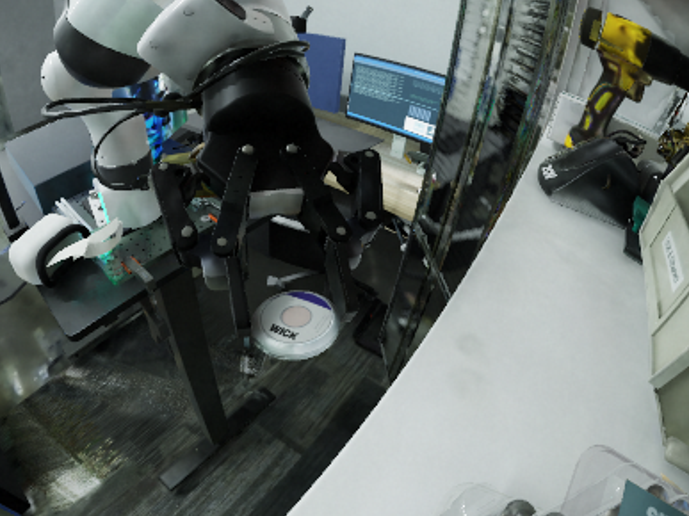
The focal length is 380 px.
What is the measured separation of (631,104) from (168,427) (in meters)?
1.854

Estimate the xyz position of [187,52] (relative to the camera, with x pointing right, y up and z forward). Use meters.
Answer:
(-0.100, 0.137, 0.211)

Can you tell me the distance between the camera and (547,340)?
8.49 inches

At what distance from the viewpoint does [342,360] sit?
1815 millimetres

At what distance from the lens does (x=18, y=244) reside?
52.2 cm

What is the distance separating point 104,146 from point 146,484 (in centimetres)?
130.6

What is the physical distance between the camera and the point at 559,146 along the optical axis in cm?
53.5

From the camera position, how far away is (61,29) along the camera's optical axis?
0.209m

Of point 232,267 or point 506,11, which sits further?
point 506,11

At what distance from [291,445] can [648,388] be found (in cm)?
148.8

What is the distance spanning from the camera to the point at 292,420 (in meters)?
1.530

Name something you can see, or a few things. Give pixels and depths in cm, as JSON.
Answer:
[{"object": "yellow black drill", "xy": [624, 79], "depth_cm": 35.7}, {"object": "black charger", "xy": [563, 171], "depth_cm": 37.0}, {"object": "round disc container", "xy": [303, 326], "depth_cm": 18.2}]

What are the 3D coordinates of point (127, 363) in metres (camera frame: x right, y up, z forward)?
(-1.049, -0.515, 1.595)

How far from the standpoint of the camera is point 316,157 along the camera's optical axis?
222 millimetres

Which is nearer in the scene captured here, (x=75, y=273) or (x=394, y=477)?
(x=394, y=477)

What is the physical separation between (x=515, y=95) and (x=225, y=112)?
70.0 centimetres

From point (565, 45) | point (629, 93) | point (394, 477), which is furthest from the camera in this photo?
point (565, 45)

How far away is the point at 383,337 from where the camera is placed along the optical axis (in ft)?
5.516
